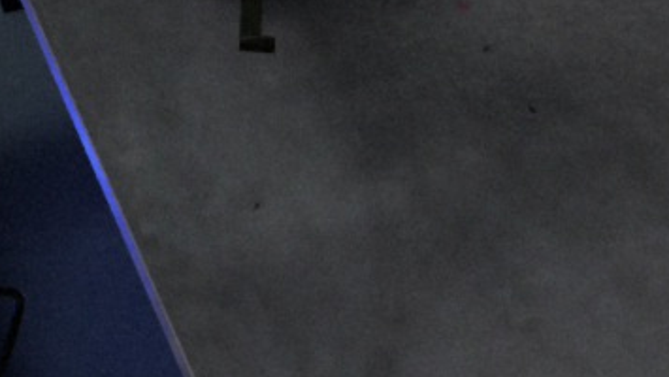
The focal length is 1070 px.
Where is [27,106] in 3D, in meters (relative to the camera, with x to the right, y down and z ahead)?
(-0.435, -0.116, 1.533)

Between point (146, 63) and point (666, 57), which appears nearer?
point (146, 63)

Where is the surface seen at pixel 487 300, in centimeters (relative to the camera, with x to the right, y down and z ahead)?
(7.9, 5.8, 55.2)

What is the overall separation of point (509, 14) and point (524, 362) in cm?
24.1

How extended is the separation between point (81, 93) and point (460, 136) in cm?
21.5

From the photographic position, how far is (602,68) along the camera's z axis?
0.651 meters

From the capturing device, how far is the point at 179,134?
1.950ft

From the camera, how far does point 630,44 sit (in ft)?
2.182

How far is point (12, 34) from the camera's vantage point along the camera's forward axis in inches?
63.19

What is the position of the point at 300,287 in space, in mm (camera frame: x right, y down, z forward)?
(-17, 50, 547)

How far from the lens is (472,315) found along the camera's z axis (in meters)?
0.546

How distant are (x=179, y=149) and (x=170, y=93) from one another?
40mm

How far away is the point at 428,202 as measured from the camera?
583 mm

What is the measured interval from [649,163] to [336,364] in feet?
0.740

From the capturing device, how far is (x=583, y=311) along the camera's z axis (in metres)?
0.553

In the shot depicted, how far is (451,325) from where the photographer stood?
542 mm

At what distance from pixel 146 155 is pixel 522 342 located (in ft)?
0.735

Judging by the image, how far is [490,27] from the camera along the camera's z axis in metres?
0.662
